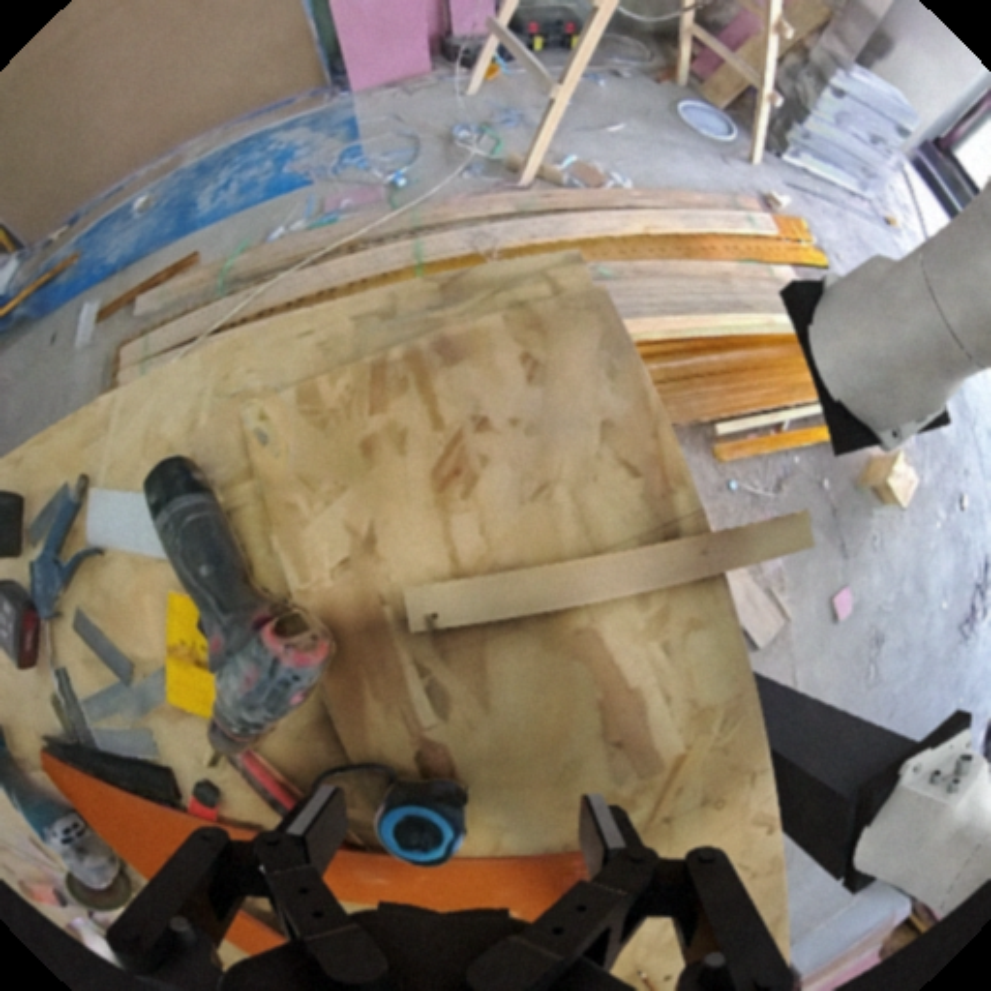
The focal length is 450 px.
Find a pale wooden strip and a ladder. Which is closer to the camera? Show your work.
Pale wooden strip: at (511, 595), depth ≈ 29.2 cm
Ladder: at (552, 111), depth ≈ 97.1 cm
Depths: 29.2 < 97.1
Answer: pale wooden strip
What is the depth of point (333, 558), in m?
0.307
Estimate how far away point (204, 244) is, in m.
1.238
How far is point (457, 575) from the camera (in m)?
0.306
